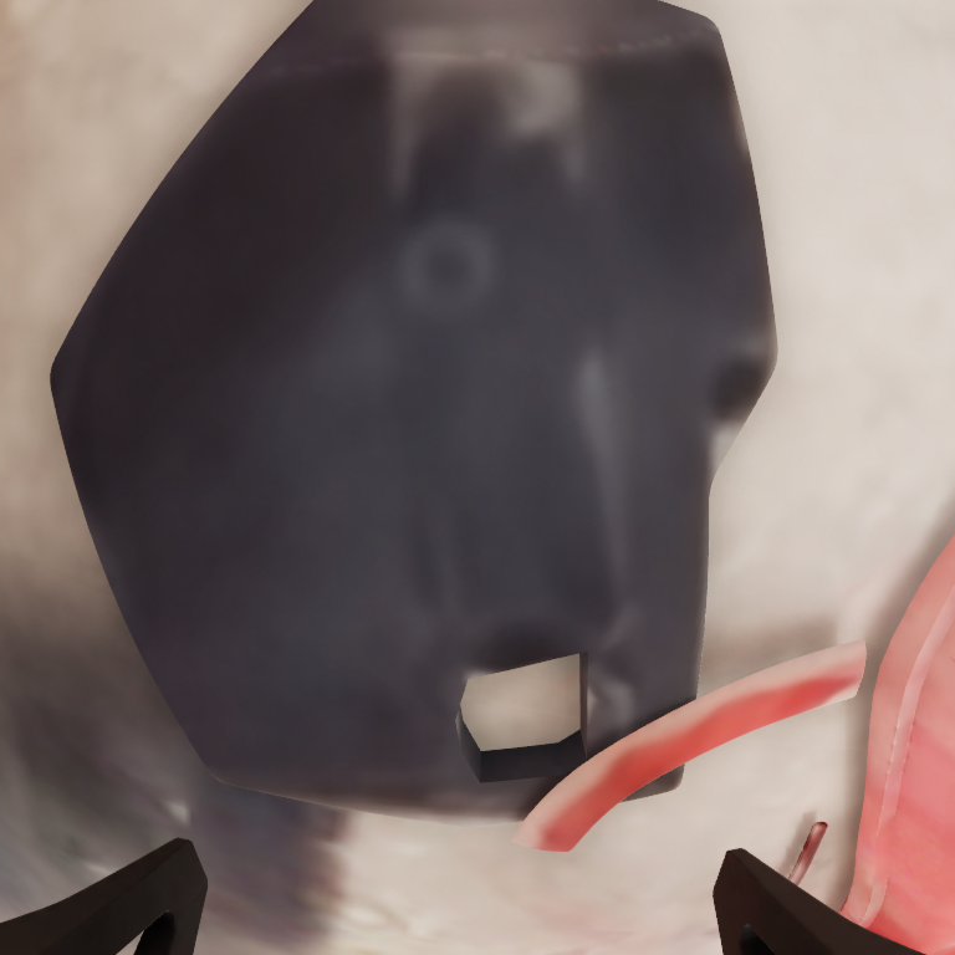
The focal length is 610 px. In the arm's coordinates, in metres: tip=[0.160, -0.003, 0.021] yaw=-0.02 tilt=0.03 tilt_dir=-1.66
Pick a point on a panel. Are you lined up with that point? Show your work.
Panel: pixel (359, 473)
Going straight down, the gripper lands at: (459, 801)
Offset right in the image ≈ -0.012 m
Offset up in the image ≈ 0.075 m
Image right, in the arm's axes = (cos(yaw), sin(yaw)) = (cos(-0.02), sin(-0.02)) = (1.000, -0.020)
Image up, in the arm's axes = (-sin(yaw), cos(yaw)) = (0.020, 1.000)
Move = offset right × image right + offset up × image up = -0.012 × (1.000, -0.020) + 0.075 × (0.020, 1.000) = (-0.011, 0.075) m
New position = tip + move = (0.160, -0.003) + (-0.011, 0.075) = (0.149, 0.072) m
Distance to move = √((-0.011)² + 0.075²) = 0.076 m
Lined up (within 0.02 m)? 0.076 ≥ 0.02, so no
